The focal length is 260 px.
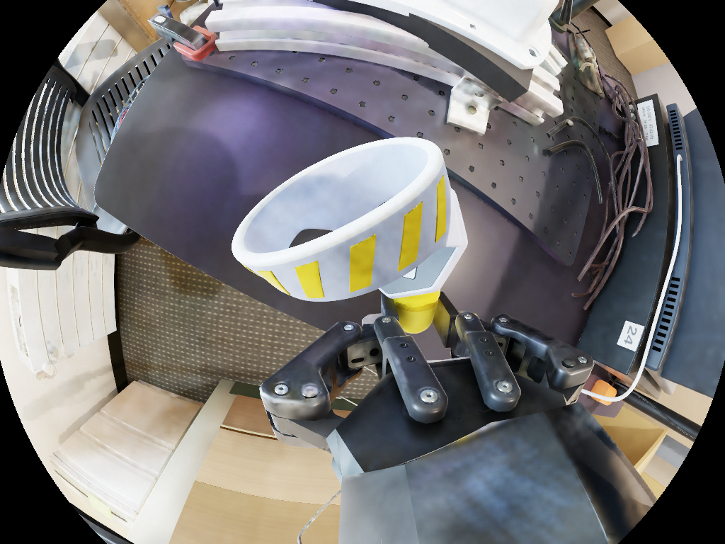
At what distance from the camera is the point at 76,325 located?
17.47 inches

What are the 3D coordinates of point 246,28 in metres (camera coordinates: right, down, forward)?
(-0.088, -0.184, 0.117)

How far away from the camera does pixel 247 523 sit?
32.4cm

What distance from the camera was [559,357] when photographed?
0.08 meters

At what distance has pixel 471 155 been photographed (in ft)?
0.61

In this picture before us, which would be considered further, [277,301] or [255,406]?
[255,406]

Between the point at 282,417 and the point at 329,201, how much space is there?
10.9 cm

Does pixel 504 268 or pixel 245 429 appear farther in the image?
pixel 245 429

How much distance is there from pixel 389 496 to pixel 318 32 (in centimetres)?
25.5

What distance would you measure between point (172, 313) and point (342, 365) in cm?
104.2

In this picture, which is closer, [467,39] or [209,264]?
[467,39]

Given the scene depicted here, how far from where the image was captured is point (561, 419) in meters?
0.03

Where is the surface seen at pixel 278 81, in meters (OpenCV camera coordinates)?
(-0.066, -0.151, 0.157)

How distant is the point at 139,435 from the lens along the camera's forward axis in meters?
0.53

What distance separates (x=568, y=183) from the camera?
0.20 metres

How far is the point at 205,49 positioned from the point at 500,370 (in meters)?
0.30

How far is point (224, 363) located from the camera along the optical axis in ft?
2.90
